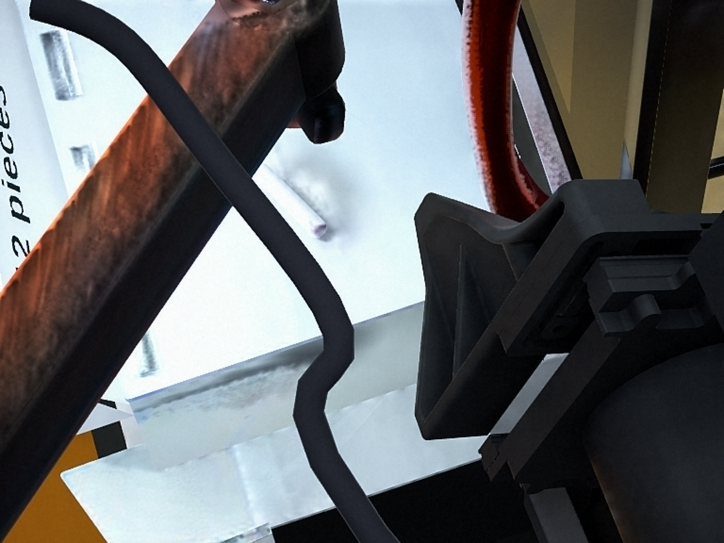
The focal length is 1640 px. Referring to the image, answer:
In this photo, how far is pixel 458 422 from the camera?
0.45 m

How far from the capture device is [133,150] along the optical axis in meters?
0.34

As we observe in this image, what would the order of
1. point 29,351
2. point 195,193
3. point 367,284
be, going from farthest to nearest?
point 367,284
point 195,193
point 29,351

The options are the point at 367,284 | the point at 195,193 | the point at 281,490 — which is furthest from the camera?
the point at 281,490

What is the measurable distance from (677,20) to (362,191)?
1.766 ft

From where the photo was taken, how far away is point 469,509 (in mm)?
1288

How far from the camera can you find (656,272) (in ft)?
1.25

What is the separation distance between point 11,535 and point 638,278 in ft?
3.64

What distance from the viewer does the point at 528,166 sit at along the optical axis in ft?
3.85

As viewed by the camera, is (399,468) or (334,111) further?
(399,468)

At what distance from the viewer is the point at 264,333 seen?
37.19 inches

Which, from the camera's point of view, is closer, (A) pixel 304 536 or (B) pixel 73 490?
(B) pixel 73 490

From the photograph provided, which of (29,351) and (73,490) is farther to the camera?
(73,490)

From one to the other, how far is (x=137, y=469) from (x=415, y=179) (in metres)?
0.25

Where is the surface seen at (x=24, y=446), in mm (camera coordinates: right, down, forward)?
(-64, 33, 312)

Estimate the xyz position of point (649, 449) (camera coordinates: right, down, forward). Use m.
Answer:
(0.068, 0.042, 0.390)

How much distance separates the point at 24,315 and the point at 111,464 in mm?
734

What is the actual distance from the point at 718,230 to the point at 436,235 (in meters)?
0.16

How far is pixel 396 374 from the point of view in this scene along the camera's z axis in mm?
1033

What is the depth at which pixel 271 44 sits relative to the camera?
1.136ft

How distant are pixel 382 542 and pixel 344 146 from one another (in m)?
0.76

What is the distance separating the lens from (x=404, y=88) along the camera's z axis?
3.378 ft

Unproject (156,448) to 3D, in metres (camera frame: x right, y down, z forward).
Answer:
(-0.126, 0.108, 1.006)
